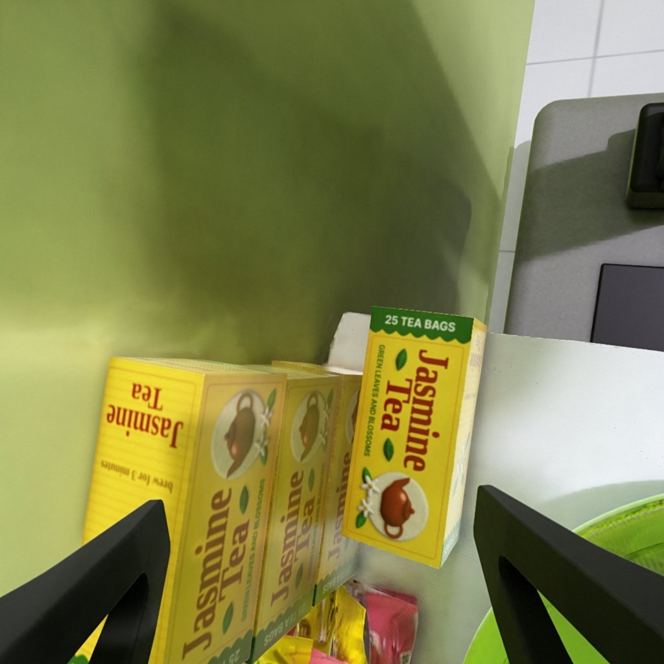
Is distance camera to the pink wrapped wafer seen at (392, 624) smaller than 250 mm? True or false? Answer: false
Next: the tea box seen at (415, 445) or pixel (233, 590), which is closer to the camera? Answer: pixel (233, 590)
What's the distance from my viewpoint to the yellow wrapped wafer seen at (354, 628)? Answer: 31.5 cm
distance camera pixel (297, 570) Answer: 27.2 cm
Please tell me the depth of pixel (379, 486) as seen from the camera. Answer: 28.9 cm
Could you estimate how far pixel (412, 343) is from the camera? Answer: 28.6 cm
